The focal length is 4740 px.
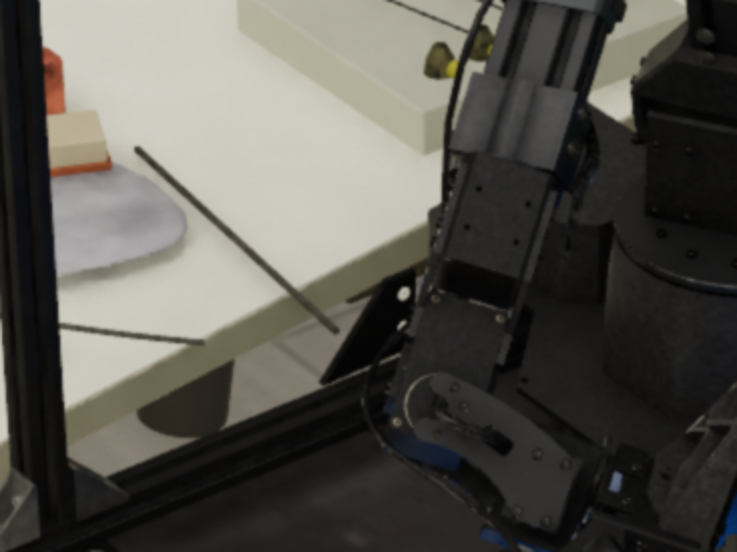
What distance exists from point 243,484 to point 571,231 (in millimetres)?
410

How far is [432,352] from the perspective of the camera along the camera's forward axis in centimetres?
185.8

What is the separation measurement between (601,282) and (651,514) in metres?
0.46

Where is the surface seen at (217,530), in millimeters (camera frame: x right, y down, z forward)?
(-70, 119, 2210)

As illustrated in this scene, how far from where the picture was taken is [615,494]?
184.2cm

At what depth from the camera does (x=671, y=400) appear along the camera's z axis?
220.4 cm

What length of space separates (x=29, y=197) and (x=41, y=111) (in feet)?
0.15

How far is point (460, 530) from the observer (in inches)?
86.91

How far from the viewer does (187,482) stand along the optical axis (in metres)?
2.22

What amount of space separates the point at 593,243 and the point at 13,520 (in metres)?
0.32

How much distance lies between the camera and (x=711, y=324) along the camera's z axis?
2178 mm

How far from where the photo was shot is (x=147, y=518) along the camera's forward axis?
2.21 meters

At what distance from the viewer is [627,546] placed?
72.27 inches

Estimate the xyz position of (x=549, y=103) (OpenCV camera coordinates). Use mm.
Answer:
(72, -68, 1888)

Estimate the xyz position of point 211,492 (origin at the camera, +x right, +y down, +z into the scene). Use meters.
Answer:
(-0.074, 0.102, 2.232)

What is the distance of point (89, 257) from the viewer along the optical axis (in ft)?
7.97
